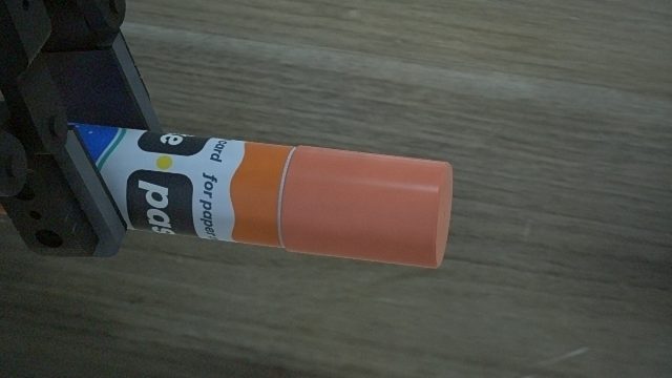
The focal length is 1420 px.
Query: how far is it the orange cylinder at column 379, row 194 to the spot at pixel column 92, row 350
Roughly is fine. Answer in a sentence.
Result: It's about 5 in.
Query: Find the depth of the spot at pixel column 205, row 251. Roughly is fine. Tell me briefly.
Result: 16 in, roughly.
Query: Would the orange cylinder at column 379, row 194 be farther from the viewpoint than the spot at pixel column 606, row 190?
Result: No
